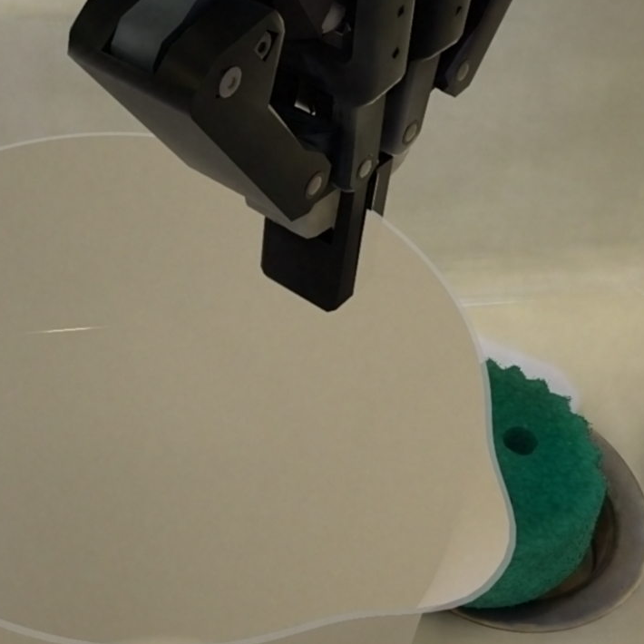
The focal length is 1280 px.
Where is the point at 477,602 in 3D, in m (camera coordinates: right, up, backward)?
(0.059, -0.106, -0.495)

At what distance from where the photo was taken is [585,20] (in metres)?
0.521

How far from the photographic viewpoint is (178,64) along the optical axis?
19.2 cm

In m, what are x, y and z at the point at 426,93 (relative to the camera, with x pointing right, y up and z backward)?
(0.022, 0.047, -0.262)

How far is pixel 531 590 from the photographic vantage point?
0.496 m

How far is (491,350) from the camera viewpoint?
0.587 meters

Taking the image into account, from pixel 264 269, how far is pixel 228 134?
8.9 centimetres

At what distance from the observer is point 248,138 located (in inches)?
8.27

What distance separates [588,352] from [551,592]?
4.34 inches

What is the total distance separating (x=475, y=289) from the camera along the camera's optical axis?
60.5cm

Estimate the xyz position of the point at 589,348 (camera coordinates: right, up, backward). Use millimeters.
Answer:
(122, -12, -592)

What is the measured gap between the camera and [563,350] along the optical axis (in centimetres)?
59.0

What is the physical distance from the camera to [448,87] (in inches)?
10.60

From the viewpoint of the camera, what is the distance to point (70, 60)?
493mm
